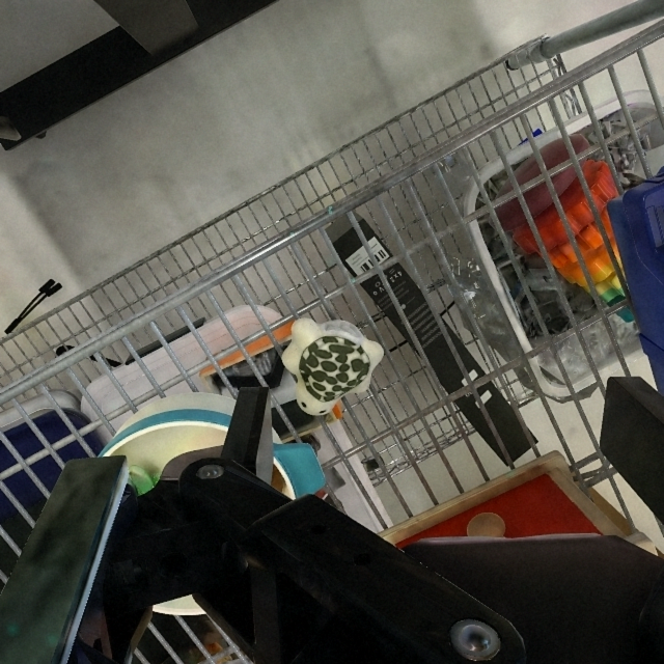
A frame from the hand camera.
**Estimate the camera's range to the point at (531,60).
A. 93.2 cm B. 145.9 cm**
A.

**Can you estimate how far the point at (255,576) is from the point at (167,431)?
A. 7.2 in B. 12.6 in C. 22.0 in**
B.

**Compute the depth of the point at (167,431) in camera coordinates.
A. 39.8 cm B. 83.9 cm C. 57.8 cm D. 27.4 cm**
A.

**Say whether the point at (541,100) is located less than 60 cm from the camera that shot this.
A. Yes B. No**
A.

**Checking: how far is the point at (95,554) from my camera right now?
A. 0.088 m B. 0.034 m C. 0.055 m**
A.

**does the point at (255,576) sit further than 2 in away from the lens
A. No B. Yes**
B.

